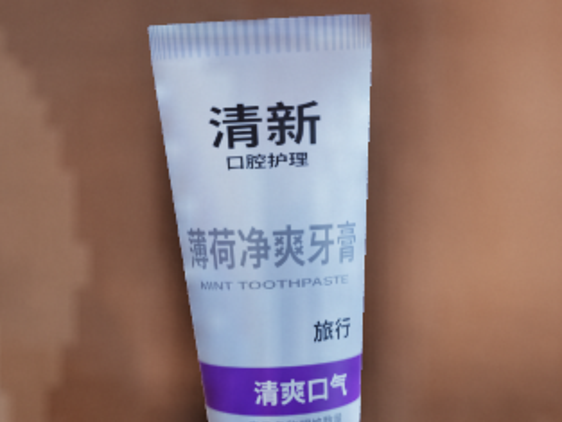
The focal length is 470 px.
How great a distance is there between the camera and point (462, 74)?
0.07 m

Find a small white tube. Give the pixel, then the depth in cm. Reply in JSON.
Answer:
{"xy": [279, 148], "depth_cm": 7.4}

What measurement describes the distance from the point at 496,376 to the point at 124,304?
0.07 meters

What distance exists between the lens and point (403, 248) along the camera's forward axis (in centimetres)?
8.1

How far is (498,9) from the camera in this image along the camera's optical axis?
0.07 meters

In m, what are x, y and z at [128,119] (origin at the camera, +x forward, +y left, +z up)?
(0.079, 0.025, 0.015)

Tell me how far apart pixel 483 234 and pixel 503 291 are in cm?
1.2

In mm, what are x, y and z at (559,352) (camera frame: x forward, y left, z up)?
(84, -53, -27)

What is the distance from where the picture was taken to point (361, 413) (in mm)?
89

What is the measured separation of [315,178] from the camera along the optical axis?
7.4cm

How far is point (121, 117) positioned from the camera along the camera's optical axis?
79 mm

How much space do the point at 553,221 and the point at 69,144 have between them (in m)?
0.08

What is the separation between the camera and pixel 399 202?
8.0 centimetres

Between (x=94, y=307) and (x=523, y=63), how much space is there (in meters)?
0.08

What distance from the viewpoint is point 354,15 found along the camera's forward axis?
73 millimetres
